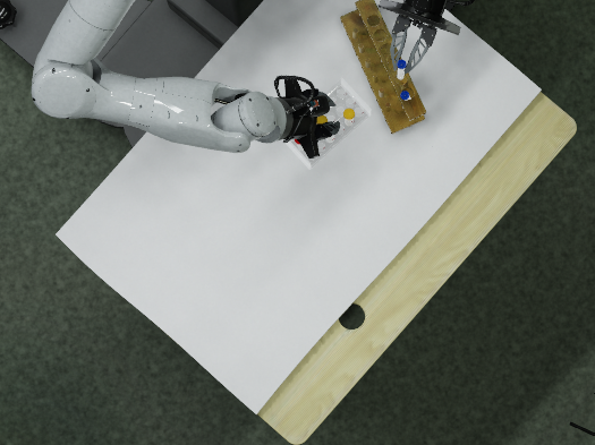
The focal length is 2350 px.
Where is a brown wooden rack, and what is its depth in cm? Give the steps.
Pixel: (380, 63)
Edge pixels: (355, 2), (410, 126)
Span in the image = sqrt((410 - 355)**2 + (126 - 2)**2) = 136 px
Real span ~ 25.2 cm
Depth = focal length * real span / span in the image = 2350 * 25.2 / 136 = 435.4 cm
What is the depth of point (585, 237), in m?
4.896
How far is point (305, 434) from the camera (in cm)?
429.8
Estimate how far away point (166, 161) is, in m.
4.351
